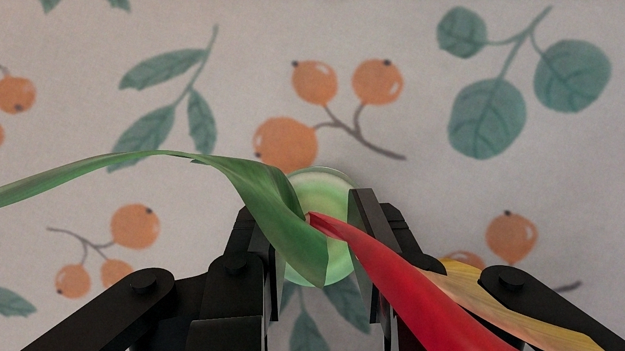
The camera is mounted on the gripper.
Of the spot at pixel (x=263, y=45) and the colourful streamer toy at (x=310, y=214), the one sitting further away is the spot at pixel (x=263, y=45).
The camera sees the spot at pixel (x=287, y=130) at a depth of 19 cm.
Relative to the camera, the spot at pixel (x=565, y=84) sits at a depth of 18 cm.
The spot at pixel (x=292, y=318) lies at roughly 19 cm from the camera.
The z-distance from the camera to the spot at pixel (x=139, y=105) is 19 cm.
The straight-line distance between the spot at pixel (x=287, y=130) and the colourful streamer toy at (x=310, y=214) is 9 cm.
